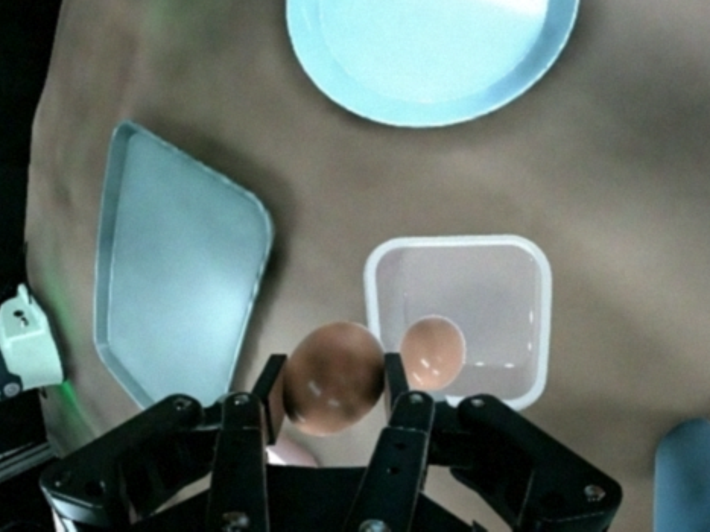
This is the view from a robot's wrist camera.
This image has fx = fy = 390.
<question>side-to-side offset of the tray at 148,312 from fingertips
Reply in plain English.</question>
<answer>Close to 23.1 cm left.</answer>
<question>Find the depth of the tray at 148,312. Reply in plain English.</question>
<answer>It's roughly 41.1 cm from the lens.</answer>
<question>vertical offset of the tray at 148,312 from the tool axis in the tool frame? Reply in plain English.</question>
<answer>Go 6.0 cm down.</answer>
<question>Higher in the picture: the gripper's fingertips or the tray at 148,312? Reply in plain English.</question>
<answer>In the picture, the tray at 148,312 appears higher than the gripper's fingertips.</answer>
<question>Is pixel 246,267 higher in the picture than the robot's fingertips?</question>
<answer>Yes.</answer>
